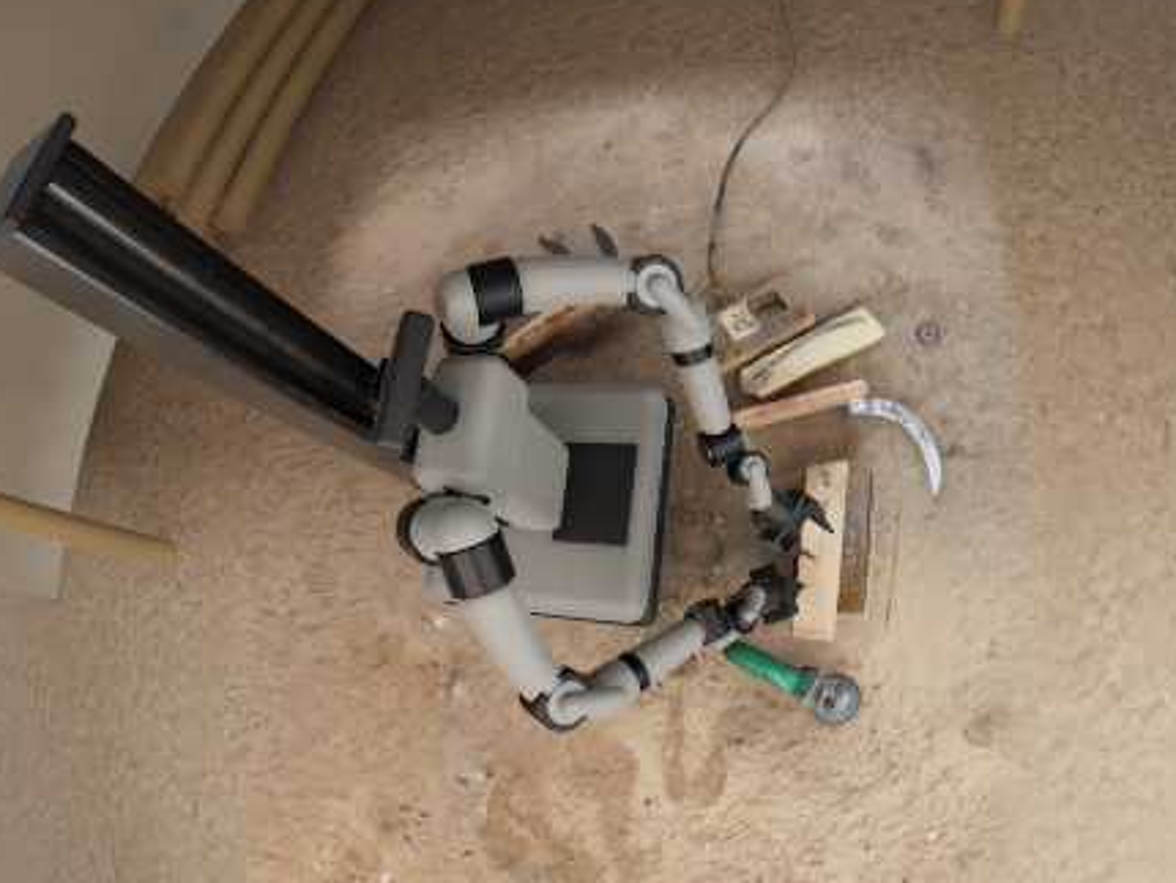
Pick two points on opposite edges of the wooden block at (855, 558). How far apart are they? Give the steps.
Actual size ≈ 29.0 cm
Endpoints: (851, 620), (862, 473)
Apparent size = √((862 − 851)² + (620 − 473)²) = 147 px
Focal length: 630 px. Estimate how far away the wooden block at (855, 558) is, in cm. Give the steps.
Depth = focal length × actual size / apparent size = 630 × 29.0 / 147 = 124.3 cm
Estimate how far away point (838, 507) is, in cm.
117.6
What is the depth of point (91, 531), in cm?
136.5
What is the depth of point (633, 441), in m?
1.22
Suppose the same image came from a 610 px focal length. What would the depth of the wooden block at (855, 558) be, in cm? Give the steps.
Depth = focal length × actual size / apparent size = 610 × 29.0 / 147 = 120.3 cm
